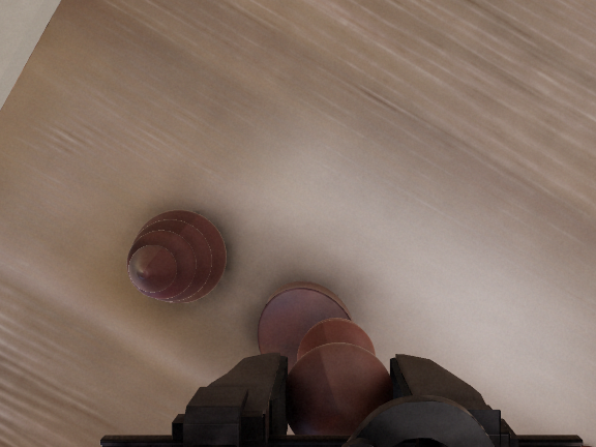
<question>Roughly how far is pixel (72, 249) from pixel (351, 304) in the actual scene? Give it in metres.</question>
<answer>~0.107 m</answer>
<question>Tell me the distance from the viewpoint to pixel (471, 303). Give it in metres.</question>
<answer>Looks like 0.227 m.</answer>
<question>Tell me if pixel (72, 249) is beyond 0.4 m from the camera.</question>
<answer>nope</answer>
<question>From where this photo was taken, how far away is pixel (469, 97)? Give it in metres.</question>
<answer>Looks like 0.223 m.</answer>
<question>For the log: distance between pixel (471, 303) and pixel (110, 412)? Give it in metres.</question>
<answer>Around 0.144 m.</answer>
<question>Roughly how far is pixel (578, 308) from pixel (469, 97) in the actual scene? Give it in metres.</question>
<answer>Around 0.090 m.</answer>
